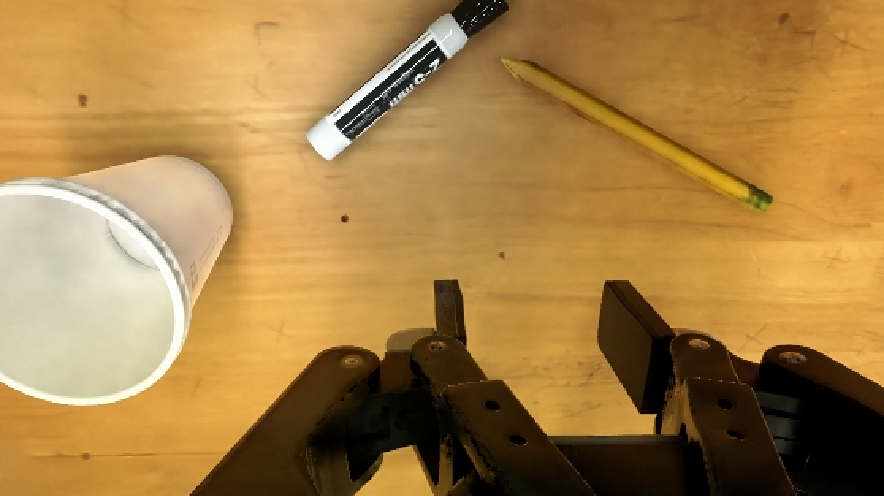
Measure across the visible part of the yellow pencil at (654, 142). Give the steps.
Real size ≈ 17.4 cm
Edges: (500, 58), (769, 205)
Size in pixels = √((769 − 500)² + (205 − 58)²) = 307 px
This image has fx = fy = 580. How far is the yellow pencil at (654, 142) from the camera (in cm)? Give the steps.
Distance from the camera = focal length × real size ÷ size in pixels = 580 × 17.4 ÷ 307 = 32.9 cm
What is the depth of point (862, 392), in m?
0.113
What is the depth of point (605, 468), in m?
0.095
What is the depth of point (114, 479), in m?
0.394
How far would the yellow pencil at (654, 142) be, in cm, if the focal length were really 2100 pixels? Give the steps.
Distance from the camera = focal length × real size ÷ size in pixels = 2100 × 17.4 ÷ 307 = 119.0 cm
